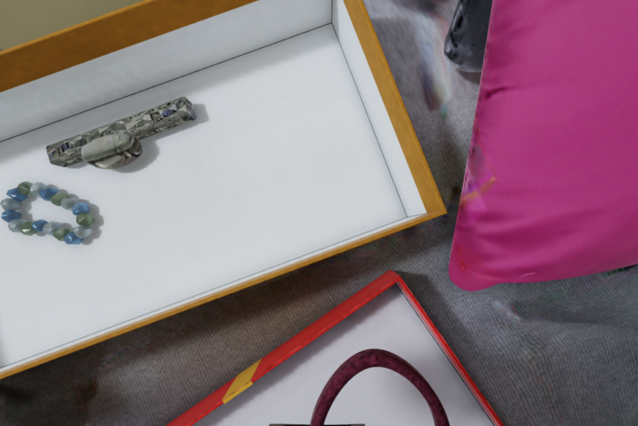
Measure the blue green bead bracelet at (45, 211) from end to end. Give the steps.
Actual size ≈ 6.8 cm
Endpoints: (1, 201), (94, 222)
Apparent size = √((94 − 1)² + (222 − 201)²) = 95 px
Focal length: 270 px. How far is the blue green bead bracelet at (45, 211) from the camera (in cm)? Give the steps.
Depth = focal length × actual size ÷ apparent size = 270 × 6.8 ÷ 95 = 19.3 cm
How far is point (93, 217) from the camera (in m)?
0.204
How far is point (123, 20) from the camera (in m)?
0.156
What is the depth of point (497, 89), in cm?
13.2
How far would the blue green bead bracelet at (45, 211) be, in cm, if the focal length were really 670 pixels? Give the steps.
Depth = focal length × actual size ÷ apparent size = 670 × 6.8 ÷ 95 = 48.0 cm
